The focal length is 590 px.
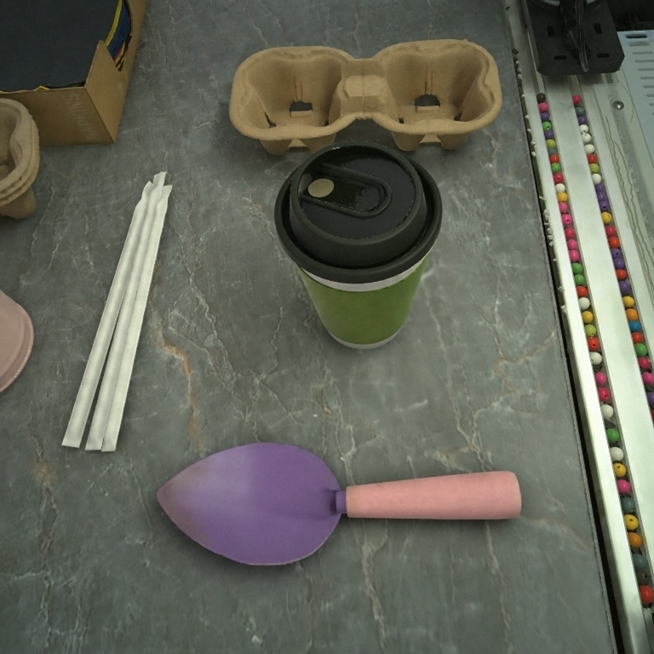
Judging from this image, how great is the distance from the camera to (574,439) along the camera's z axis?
0.37 meters

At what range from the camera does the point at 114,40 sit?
52.9cm

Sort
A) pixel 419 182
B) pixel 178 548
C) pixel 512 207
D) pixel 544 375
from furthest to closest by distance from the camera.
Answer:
pixel 512 207 → pixel 544 375 → pixel 178 548 → pixel 419 182

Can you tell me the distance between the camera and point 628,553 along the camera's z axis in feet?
1.11

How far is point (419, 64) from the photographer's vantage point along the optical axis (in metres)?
0.49

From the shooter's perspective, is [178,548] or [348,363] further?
[348,363]

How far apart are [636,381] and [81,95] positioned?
0.47m

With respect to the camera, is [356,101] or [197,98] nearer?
[356,101]

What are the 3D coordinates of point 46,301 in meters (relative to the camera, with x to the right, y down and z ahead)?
(-0.212, -0.020, 0.448)

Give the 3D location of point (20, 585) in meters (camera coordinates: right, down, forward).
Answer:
(-0.182, 0.154, 0.352)

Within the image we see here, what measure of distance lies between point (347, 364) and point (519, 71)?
32.4 centimetres

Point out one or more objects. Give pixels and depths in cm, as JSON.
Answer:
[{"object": "white wrapped straws", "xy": [136, 271], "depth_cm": 44.4}, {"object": "brown cardboard cup carrier", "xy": [464, 74], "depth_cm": 49.0}, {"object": "black cup lid", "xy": [362, 217], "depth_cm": 30.3}, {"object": "purple utensil", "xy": [245, 501], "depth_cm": 35.7}, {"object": "brown cardboard box", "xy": [55, 117], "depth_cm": 49.6}]

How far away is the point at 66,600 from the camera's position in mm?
346

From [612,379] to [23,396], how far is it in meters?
0.40

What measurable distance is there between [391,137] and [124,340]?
0.27 metres

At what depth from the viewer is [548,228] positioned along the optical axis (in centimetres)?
44.7

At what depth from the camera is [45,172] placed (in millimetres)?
512

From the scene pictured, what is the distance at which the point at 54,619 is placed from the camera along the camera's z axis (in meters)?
0.34
